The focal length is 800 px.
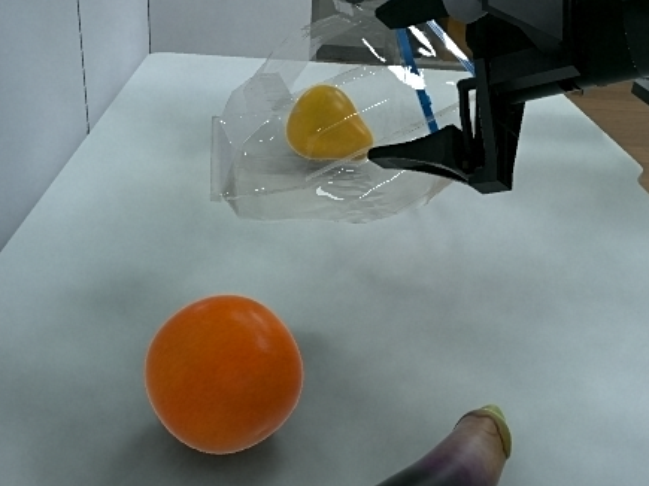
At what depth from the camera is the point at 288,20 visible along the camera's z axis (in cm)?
146.5

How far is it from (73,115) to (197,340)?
486mm

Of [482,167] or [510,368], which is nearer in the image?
[482,167]

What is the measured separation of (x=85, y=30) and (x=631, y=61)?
1.936 ft

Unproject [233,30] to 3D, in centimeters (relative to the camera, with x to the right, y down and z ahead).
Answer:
(-15.4, -36.0, 135.7)

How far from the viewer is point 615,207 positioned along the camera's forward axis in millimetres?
750

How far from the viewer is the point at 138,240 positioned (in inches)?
24.50

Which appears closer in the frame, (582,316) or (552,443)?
(552,443)

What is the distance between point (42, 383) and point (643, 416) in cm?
34.6

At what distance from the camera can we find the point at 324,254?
2.042 feet

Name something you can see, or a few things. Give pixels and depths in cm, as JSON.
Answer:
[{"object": "orange fruit", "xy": [231, 400], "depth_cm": 36.8}]

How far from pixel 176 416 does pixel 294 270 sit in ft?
0.763

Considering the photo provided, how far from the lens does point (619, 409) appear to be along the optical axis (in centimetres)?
46.5

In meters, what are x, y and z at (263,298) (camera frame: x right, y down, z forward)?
(-0.042, 0.039, 0.554)

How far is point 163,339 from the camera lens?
0.385 meters

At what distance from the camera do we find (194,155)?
80.0cm

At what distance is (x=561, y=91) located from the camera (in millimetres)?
457

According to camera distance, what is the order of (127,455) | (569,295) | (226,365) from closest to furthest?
(226,365), (127,455), (569,295)
